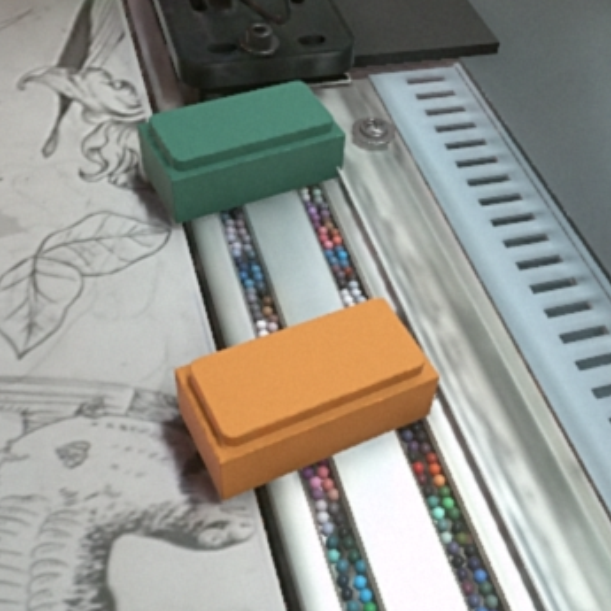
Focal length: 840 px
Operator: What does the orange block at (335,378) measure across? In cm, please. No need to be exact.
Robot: 4
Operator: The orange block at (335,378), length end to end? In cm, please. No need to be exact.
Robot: 6
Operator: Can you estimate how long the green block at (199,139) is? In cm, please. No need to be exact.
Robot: 7
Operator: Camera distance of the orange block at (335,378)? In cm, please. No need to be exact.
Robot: 22
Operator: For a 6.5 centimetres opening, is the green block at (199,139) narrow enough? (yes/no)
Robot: yes
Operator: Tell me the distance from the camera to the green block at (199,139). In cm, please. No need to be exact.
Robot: 27
